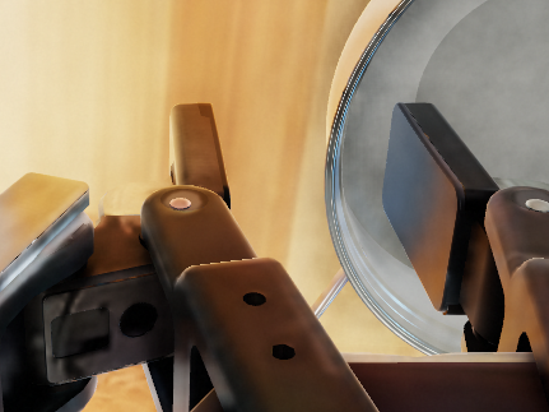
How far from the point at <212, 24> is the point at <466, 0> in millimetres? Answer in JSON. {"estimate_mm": 50}
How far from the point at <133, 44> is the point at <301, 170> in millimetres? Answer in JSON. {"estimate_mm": 46}
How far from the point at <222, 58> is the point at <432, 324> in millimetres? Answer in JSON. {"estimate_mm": 69}
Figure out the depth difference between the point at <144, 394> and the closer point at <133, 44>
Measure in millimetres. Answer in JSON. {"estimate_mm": 59}
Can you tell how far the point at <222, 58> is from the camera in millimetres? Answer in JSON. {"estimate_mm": 187}
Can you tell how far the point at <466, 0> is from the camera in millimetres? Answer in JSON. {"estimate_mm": 187}
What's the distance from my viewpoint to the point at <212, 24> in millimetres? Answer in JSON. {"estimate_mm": 184}
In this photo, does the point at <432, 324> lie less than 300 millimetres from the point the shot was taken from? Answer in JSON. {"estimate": true}
